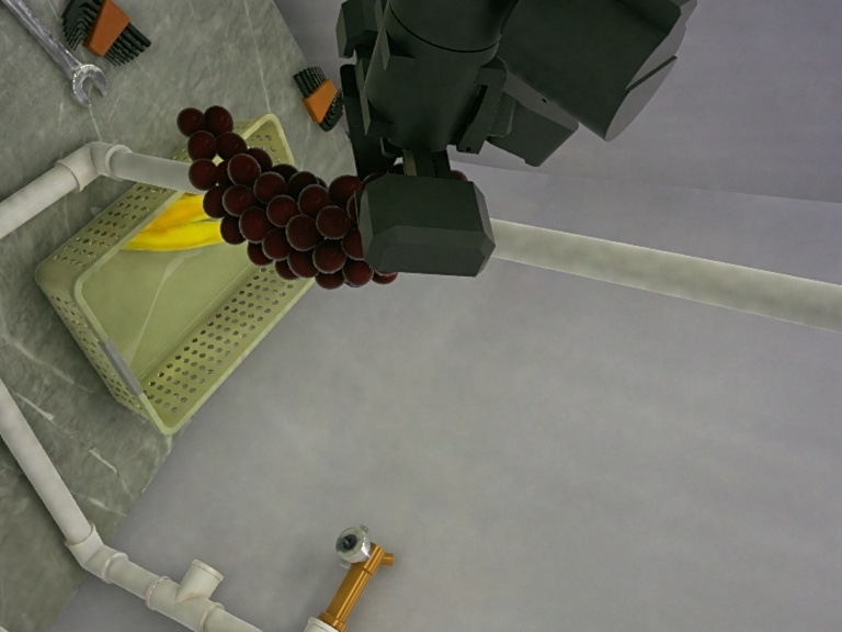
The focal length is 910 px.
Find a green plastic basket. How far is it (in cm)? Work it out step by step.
Location: (154, 290)
Endpoints: (89, 222), (241, 362)
Size in the image = √((241 − 89)² + (362 − 222)²) = 207 px
Actual size ≈ 21.6 cm
Distance = focal length × actual size / size in the image = 910 × 21.6 / 207 = 95.0 cm
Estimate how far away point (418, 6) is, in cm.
40.4
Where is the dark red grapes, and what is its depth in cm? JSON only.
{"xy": [281, 224], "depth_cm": 53.3}
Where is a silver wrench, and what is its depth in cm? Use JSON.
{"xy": [40, 30], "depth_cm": 79.6}
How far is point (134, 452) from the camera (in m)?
0.996
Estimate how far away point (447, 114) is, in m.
0.449
